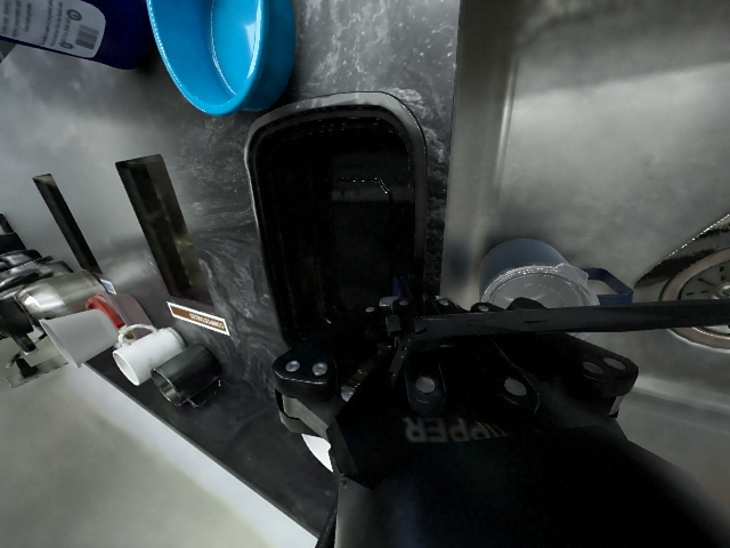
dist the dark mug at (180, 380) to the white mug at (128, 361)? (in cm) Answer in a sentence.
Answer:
It comes to 10.9 centimetres.
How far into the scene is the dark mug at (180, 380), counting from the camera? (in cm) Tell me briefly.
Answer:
Roughly 41.4 centimetres from the viewpoint.
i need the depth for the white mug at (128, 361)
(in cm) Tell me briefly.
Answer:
Maybe 42.6 centimetres.
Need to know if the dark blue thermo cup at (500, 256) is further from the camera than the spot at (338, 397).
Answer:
yes
